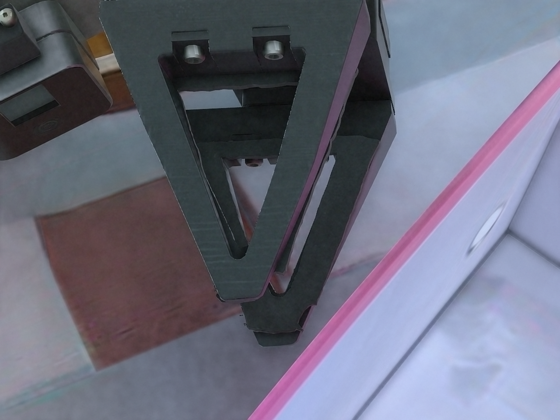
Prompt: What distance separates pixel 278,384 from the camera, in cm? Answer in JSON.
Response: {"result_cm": 35.0}

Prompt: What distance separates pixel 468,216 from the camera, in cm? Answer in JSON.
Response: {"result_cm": 42.0}

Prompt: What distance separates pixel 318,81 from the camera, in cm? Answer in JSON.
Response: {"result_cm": 38.1}

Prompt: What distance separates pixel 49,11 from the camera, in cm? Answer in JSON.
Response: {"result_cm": 43.7}

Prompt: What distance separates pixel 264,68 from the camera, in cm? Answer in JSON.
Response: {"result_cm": 39.6}

